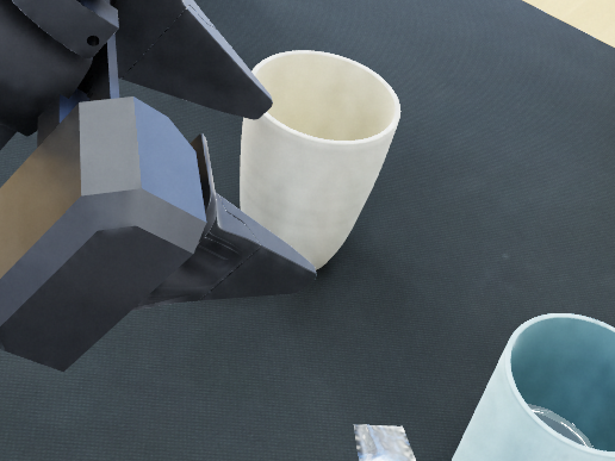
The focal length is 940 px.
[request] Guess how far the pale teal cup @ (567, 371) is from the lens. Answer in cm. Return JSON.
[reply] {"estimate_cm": 41.1}
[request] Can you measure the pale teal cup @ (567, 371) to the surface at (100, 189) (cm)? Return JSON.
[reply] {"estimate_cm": 27.1}
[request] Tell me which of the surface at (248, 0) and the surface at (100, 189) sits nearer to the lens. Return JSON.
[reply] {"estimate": "surface at (100, 189)"}
